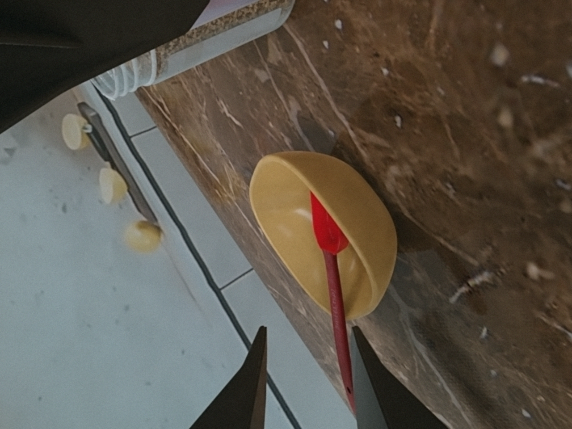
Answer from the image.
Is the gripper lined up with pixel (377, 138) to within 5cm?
No.

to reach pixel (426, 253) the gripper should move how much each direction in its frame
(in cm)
right 6.0, then up 2.0, then forward 4.4

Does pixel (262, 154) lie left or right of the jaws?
left

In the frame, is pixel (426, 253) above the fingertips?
Yes.

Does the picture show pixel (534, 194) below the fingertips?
No.

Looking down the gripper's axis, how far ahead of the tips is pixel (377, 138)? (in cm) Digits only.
4.4

